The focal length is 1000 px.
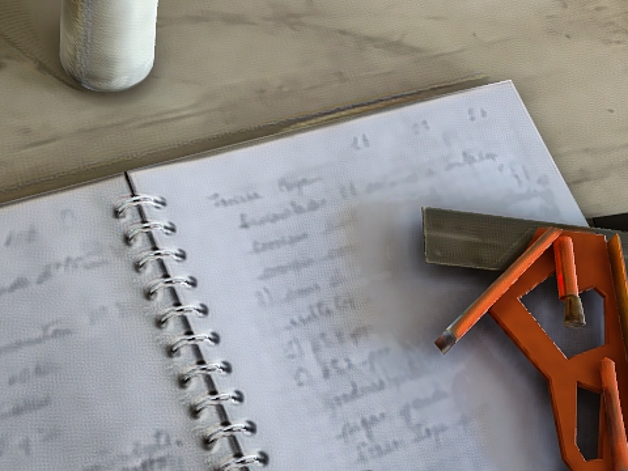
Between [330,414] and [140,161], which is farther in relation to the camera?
[140,161]

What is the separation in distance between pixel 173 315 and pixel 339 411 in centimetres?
7.4

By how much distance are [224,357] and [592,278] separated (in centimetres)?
16.3

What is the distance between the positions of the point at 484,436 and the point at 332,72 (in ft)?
0.60

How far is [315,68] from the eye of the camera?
472 millimetres

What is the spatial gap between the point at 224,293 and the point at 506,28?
0.719 ft

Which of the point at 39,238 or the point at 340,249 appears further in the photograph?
the point at 340,249

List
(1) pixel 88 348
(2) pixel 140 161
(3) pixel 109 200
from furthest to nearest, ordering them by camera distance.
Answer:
(2) pixel 140 161, (3) pixel 109 200, (1) pixel 88 348

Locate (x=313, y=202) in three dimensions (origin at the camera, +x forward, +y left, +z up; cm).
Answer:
(42.6, 0.0, 1.4)

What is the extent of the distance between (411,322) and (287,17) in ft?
0.55

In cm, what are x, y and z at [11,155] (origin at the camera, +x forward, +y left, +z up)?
(41.5, 12.7, 3.4)

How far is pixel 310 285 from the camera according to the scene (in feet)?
1.34

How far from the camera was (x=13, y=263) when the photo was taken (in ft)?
1.25

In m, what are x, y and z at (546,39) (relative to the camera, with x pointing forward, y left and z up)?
(0.513, -0.119, 0.100)

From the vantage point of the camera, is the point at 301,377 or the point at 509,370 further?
the point at 509,370

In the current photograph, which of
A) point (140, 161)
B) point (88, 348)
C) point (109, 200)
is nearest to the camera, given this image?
point (88, 348)

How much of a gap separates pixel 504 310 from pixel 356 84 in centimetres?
13.3

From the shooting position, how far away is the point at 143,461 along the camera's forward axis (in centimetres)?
35.7

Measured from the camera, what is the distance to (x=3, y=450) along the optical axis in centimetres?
35.0

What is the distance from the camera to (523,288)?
16.52 inches

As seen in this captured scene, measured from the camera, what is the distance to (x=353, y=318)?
0.41 metres

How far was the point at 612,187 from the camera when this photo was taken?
1.568 feet

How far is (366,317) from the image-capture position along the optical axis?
0.41 meters
